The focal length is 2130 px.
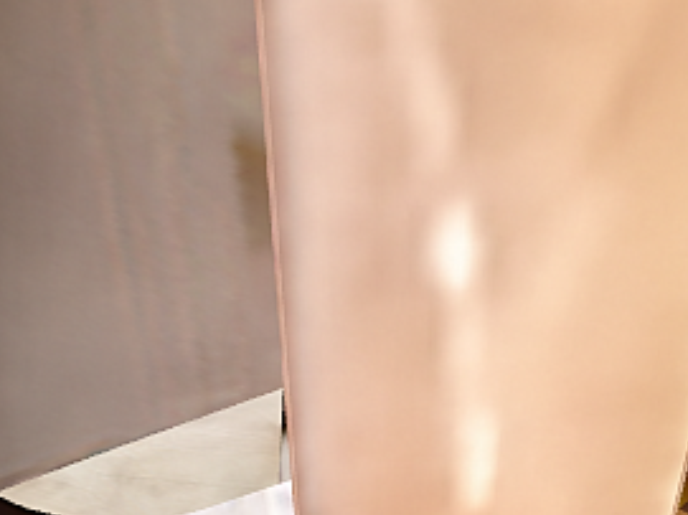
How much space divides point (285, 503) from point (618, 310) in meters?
0.13

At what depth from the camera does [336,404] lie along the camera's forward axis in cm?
18.3

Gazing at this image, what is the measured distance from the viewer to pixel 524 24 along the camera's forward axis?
0.14 meters

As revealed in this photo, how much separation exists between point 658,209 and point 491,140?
0.049ft

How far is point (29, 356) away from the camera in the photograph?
235mm

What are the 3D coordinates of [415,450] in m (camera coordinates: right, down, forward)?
(0.006, 0.017, 0.189)

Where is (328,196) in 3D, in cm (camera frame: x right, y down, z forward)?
(-0.1, -0.4, 15.8)

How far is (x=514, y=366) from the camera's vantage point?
0.581 ft

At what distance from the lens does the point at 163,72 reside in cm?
19.4

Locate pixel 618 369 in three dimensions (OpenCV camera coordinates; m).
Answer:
(0.023, 0.009, 0.177)

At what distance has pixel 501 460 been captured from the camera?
0.19 metres

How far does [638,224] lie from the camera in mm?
160

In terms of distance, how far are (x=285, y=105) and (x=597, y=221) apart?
0.087 ft

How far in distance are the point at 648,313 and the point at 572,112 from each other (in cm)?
2.7

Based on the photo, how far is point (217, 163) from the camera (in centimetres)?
20.5

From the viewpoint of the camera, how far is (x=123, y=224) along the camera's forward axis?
0.700 ft
